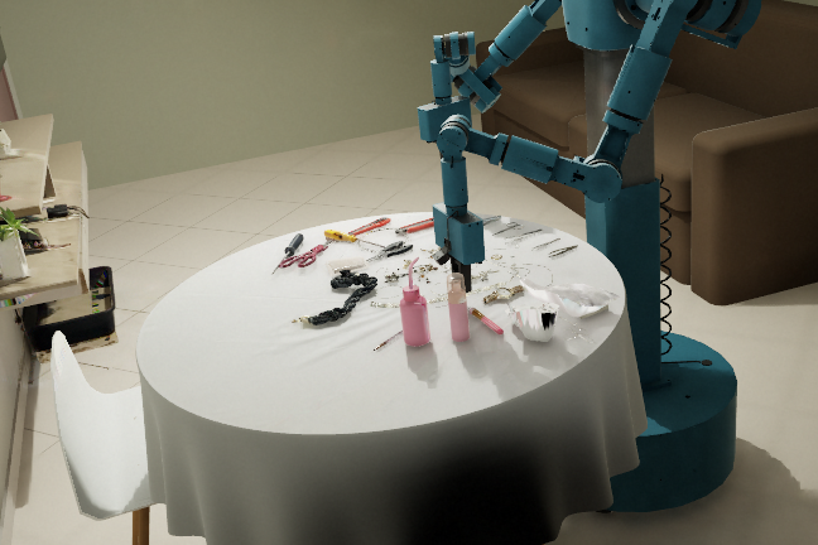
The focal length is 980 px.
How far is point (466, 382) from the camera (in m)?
1.700
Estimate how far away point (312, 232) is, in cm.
245.1
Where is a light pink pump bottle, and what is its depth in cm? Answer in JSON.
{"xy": [455, 312], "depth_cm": 181.1}
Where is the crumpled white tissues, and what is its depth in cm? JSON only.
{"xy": [538, 321], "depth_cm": 176.5}
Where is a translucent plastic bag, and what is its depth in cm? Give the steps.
Pixel: (564, 298)
Opposite edges: (531, 295), (611, 302)
Span in the image = √((611 − 531)² + (302 − 295)²) = 80 px
Real span ≈ 15.3 cm
Distance = focal length × real span / span in the image = 980 × 15.3 / 80 = 187.4 cm
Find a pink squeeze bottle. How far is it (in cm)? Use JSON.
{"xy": [418, 323], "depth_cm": 181.7}
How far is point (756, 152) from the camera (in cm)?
327.6
